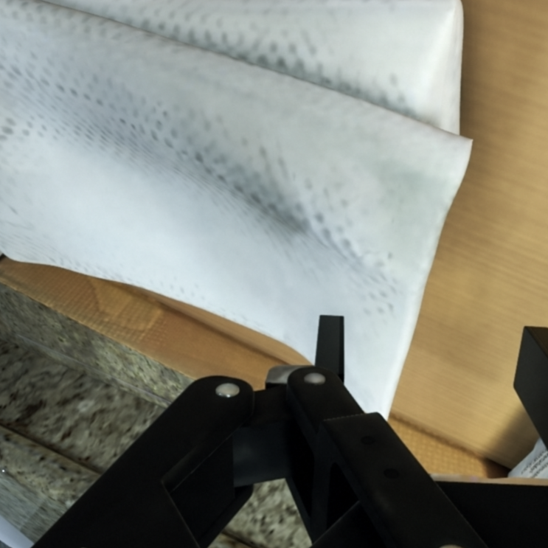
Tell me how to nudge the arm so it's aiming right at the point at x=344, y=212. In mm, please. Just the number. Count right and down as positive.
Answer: -26, -37
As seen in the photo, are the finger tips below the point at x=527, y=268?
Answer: Yes.
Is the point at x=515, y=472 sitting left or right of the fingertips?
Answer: right
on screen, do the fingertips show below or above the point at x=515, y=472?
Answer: Above.
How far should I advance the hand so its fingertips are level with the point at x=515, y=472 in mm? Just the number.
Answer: 125
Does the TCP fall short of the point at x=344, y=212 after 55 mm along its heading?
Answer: No.
